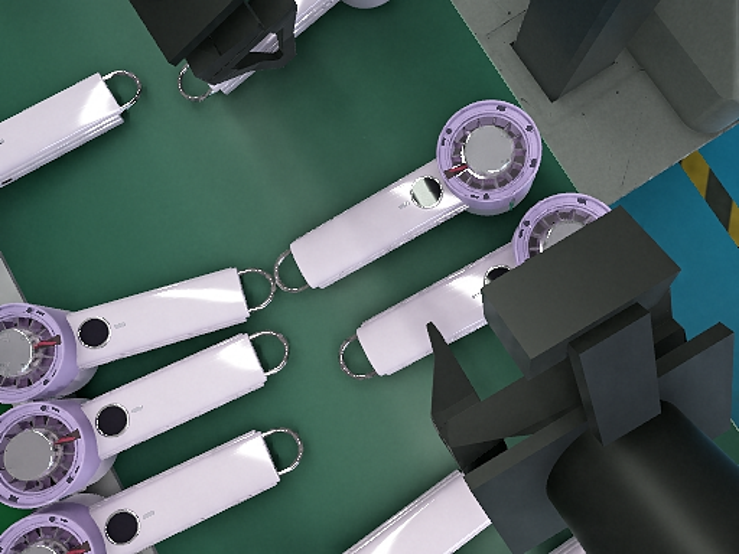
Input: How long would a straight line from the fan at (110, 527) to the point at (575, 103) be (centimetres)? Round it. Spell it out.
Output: eighty-five centimetres
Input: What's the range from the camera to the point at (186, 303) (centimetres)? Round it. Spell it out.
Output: thirty-seven centimetres
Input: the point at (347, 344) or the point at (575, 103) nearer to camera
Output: the point at (347, 344)
